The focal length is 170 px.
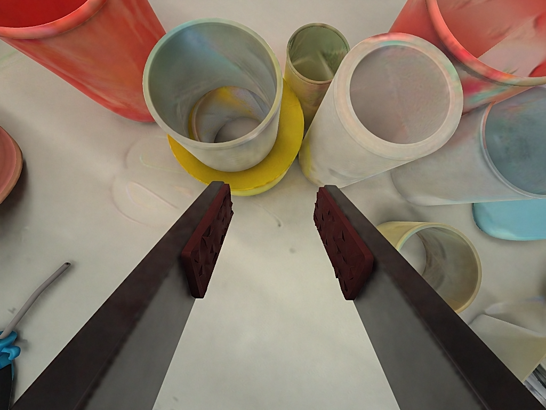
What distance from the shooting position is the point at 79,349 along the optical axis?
0.021 meters

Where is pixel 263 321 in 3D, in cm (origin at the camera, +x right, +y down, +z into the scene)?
(-1.2, 14.5, 20.6)

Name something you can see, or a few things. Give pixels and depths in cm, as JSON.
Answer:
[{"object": "hollow grey cylinder", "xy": [176, 69], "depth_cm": 12.5}, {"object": "blue air blow gun", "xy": [8, 337], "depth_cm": 18.5}, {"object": "hollow white cylinder", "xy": [390, 99], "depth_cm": 14.7}]

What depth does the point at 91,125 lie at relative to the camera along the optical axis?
0.213 m

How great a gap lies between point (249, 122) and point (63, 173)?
243 millimetres

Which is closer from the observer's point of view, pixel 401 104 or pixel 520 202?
pixel 401 104

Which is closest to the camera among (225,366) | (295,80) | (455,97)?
(455,97)

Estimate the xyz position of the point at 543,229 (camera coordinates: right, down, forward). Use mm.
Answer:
(321, 29, 196)

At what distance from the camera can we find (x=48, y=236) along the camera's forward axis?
0.662 ft

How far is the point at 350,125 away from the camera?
104mm

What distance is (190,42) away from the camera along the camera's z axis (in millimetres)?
118

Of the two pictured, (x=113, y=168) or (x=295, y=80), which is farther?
(x=113, y=168)

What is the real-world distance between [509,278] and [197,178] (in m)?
0.414

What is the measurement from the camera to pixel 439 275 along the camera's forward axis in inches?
7.83

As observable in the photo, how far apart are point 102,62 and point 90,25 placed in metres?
0.024

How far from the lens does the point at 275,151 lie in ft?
0.530

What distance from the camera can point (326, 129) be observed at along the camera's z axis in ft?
0.412

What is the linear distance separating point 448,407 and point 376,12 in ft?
1.305
